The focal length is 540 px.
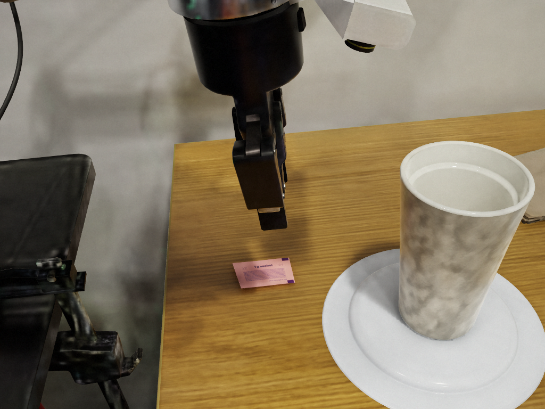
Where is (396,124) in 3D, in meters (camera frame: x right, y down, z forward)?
(0.169, -0.109, 0.738)

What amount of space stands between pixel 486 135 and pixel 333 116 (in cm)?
20.2

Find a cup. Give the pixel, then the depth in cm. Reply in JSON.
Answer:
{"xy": [443, 288], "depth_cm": 40.0}

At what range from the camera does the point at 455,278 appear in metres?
0.389

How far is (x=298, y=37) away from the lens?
34.9 centimetres

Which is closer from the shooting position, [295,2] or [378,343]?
[295,2]

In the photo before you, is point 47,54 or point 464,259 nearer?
point 464,259

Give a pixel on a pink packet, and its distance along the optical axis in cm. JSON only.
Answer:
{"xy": [280, 267], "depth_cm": 53.0}

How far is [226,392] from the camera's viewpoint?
16.89 inches

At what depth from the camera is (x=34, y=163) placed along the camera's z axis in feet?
1.681

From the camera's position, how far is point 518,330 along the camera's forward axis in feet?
1.503

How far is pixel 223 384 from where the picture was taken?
1.425 feet

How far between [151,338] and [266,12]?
795 millimetres

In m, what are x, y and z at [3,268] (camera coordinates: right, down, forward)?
(-0.201, 0.048, 0.404)

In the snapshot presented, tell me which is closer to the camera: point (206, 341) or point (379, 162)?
point (206, 341)

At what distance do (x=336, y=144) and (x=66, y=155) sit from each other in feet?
1.113

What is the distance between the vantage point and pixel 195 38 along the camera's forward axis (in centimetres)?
33.7

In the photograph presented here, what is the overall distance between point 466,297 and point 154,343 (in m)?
0.727

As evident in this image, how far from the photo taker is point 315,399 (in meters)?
0.420
